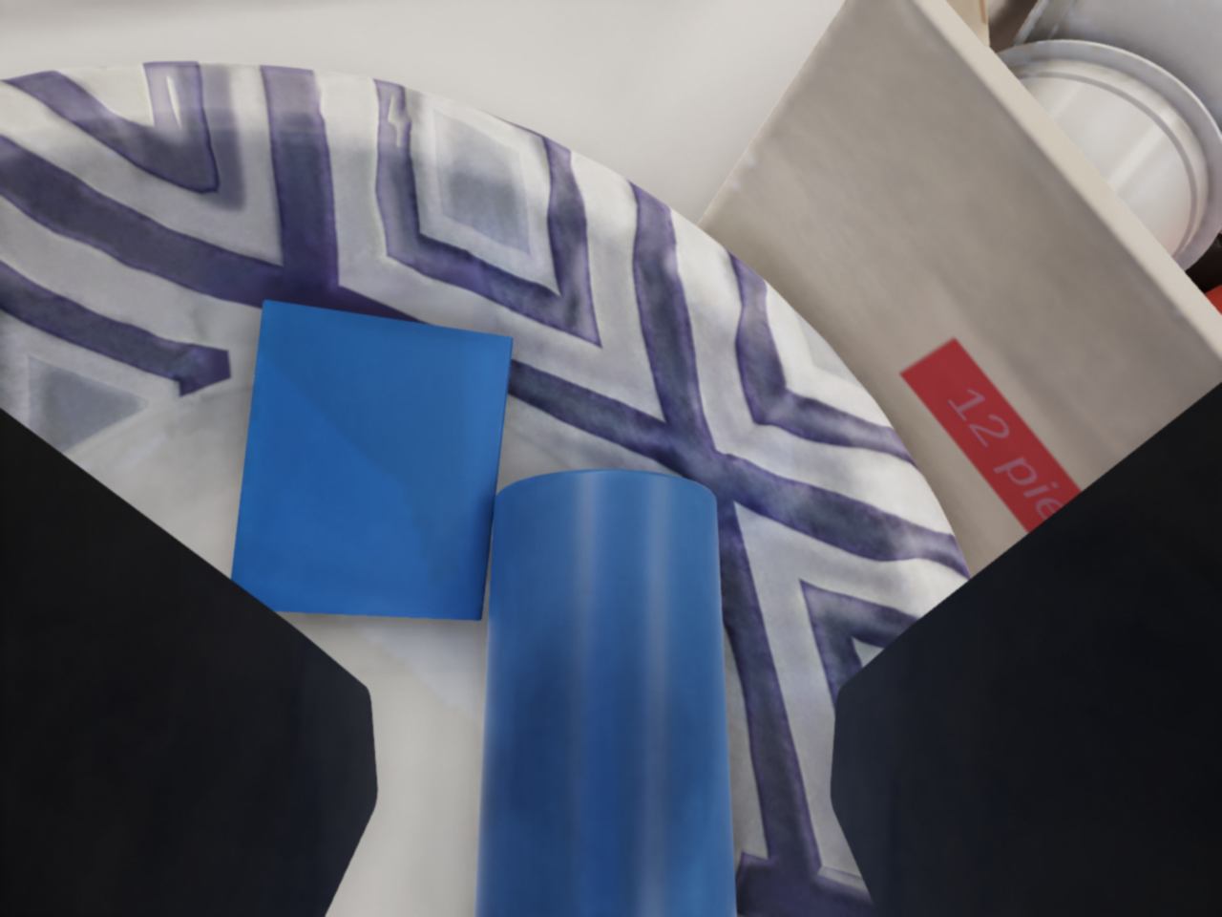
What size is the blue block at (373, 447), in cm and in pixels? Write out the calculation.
True size ≈ 3.7 cm
Edge pixels: (354, 615), (388, 318)
Apparent size = sqrt((388 - 354)^2 + (615 - 318)^2) = 299 px
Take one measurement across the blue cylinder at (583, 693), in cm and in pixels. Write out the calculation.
True size ≈ 2.7 cm
Edge pixels: (484, 693), (725, 693)
Apparent size = 725 - 484 = 241 px
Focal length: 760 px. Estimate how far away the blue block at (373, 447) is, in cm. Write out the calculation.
Distance = focal length * true size / apparent size = 760 * 3.7 / 299 = 9.4 cm
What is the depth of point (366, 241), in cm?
9.6
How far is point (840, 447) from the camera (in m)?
0.094
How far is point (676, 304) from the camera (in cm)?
9.7
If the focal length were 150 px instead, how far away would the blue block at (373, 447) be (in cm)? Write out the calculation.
Distance = focal length * true size / apparent size = 150 * 3.7 / 299 = 1.9 cm
